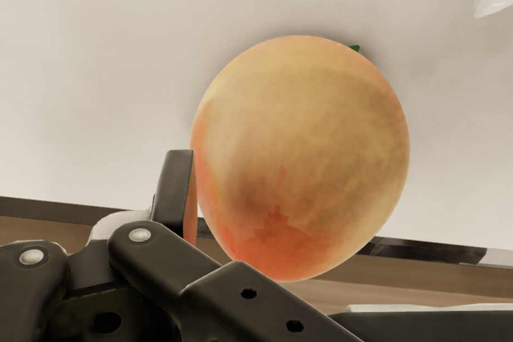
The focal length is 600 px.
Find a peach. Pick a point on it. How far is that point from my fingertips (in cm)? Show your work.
Where the fingertips would meet: at (351, 158), depth ≈ 16.7 cm
Peach: at (332, 153), depth ≈ 16.3 cm
Forward = object depth − fingertip depth = 16.3 − 16.7 = -0.4 cm
Right of the fingertips ≈ -0.6 cm
Down from the fingertips ≈ -0.1 cm
Total distance = √(forward² + right² + down²) = √((-0.4)² + (-0.6)² + (-0.1)²) = 0.7 cm
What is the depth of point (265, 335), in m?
0.080
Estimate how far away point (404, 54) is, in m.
0.210
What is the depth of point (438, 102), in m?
0.227
